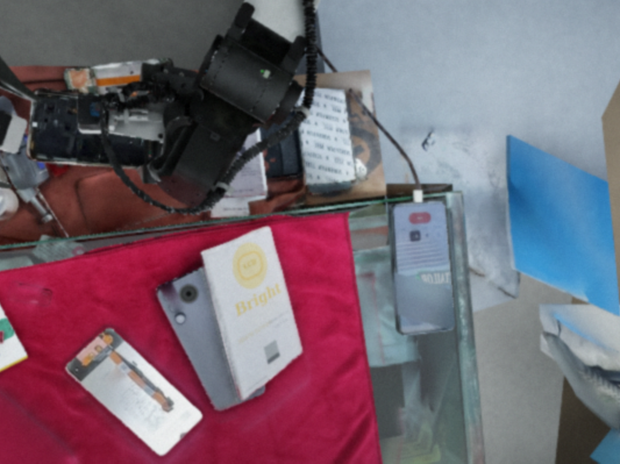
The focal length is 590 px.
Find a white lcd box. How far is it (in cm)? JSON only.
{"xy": [247, 258], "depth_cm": 72.6}
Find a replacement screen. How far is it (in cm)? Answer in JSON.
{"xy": [168, 411], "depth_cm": 72.5}
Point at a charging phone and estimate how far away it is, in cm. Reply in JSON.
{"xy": [417, 301], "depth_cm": 79.0}
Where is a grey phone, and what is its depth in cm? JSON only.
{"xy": [200, 326], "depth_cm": 72.6}
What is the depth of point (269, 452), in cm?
75.7
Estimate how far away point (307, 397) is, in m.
0.767
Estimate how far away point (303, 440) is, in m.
0.767
